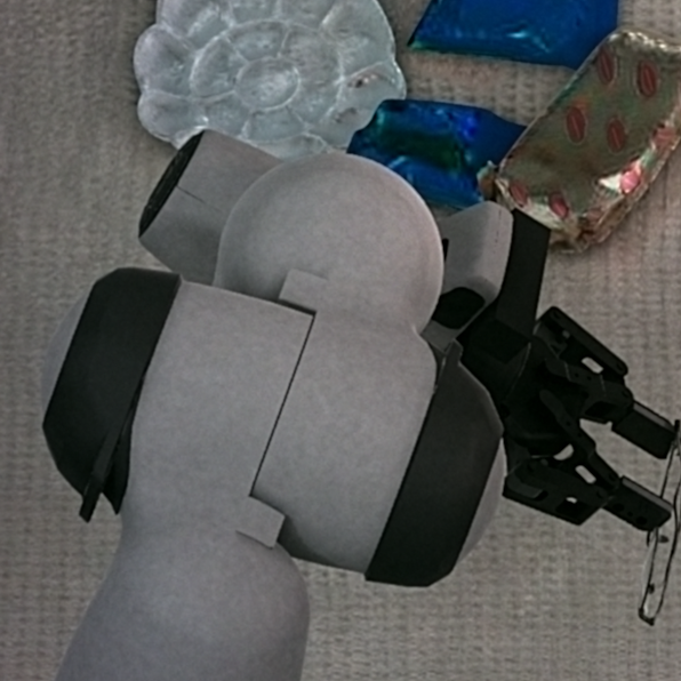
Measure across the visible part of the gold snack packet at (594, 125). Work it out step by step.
Physical size ≈ 7.9 cm
Edge pixels: (560, 92), (652, 181)
Size in the image = √((652 − 560)² + (181 − 92)²) = 128 px
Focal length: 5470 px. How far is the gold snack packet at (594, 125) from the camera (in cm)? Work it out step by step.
Distance = focal length × physical size / size in the image = 5470 × 7.9 / 128 = 337.6 cm
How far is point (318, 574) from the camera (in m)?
3.19
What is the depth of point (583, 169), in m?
3.31
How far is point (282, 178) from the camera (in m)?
2.60
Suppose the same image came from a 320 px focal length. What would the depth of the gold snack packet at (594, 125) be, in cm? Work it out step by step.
Distance = focal length × physical size / size in the image = 320 × 7.9 / 128 = 19.8 cm
